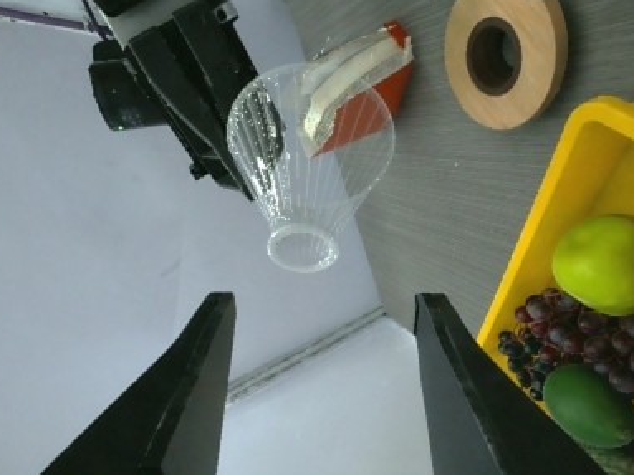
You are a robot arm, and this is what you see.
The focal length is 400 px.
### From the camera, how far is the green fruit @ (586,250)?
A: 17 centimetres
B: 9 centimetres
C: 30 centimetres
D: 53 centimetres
C: 30 centimetres

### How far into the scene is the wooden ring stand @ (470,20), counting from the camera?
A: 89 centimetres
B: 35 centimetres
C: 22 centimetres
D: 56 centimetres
B: 35 centimetres

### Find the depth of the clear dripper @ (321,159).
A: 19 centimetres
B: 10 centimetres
A: 19 centimetres

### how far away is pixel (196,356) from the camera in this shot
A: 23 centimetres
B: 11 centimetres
B: 11 centimetres

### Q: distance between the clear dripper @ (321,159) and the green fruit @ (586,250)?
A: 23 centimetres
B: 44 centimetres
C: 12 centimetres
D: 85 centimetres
A: 23 centimetres

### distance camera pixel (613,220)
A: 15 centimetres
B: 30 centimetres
B: 30 centimetres

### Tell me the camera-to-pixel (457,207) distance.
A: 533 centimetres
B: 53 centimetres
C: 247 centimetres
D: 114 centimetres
B: 53 centimetres

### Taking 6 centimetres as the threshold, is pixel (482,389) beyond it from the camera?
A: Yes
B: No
A: Yes

